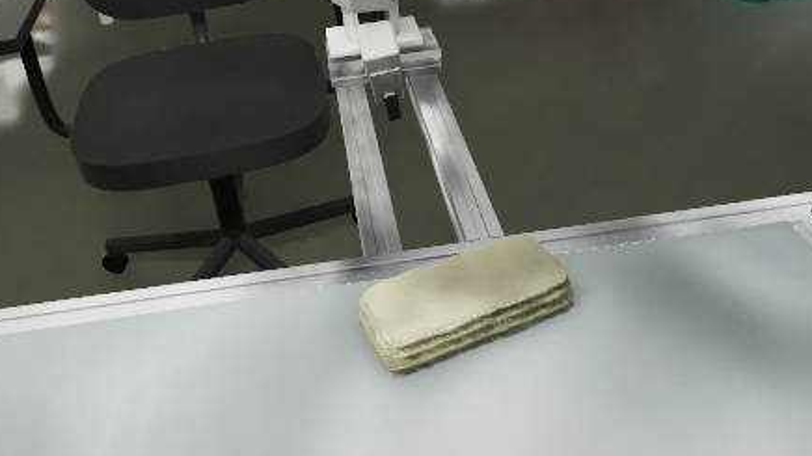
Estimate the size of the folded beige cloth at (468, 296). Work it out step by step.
Physical size ≈ 13.8 cm
Endpoints: (367, 336), (558, 262)
Apparent size = √((558 - 367)² + (336 - 262)²) = 205 px
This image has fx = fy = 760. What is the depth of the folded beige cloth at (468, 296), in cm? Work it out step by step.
Distance = focal length · physical size / apparent size = 760 · 13.8 / 205 = 51.2 cm
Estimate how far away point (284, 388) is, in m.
0.484
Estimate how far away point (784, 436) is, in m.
0.417
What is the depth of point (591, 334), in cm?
49.3
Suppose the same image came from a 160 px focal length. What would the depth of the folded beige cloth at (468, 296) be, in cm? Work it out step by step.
Distance = focal length · physical size / apparent size = 160 · 13.8 / 205 = 10.8 cm
